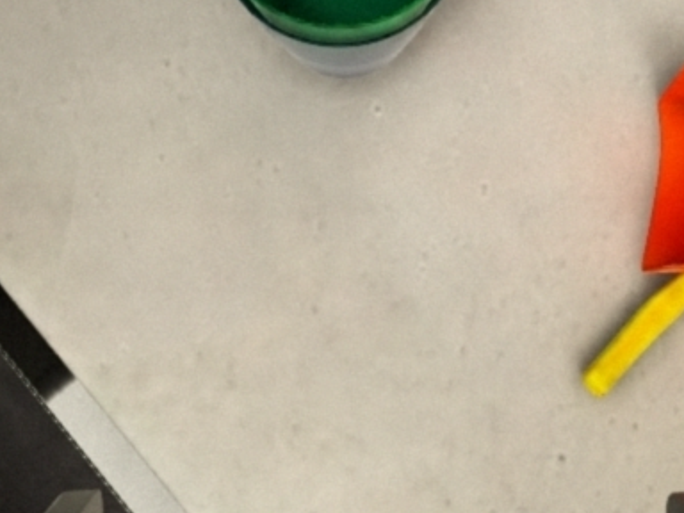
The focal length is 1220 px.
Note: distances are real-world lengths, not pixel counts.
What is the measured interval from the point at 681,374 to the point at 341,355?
122 millimetres

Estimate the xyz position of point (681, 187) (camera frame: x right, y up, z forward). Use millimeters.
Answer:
(124, 25, 444)

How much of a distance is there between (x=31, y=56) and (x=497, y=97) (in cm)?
17.7

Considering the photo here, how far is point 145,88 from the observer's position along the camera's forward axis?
45.8cm

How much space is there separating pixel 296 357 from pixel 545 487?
100 millimetres

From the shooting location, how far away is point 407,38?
40.1 cm

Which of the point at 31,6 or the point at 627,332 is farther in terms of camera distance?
the point at 31,6

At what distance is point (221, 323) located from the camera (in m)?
0.445

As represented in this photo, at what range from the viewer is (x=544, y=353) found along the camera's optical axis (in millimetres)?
440

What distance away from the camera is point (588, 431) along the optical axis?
0.436 m

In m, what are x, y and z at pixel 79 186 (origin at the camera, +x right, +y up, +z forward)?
(-0.097, 0.026, 0.454)

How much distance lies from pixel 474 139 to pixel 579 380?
3.77 inches

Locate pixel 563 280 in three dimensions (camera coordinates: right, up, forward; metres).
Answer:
(0.081, -0.009, 0.444)

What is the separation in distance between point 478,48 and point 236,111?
0.094 metres

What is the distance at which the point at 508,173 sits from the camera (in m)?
0.450

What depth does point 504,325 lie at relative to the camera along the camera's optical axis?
44.2 centimetres

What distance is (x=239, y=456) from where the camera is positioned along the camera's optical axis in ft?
1.437

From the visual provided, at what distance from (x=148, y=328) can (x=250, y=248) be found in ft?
0.153

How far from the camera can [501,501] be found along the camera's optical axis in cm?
43.3
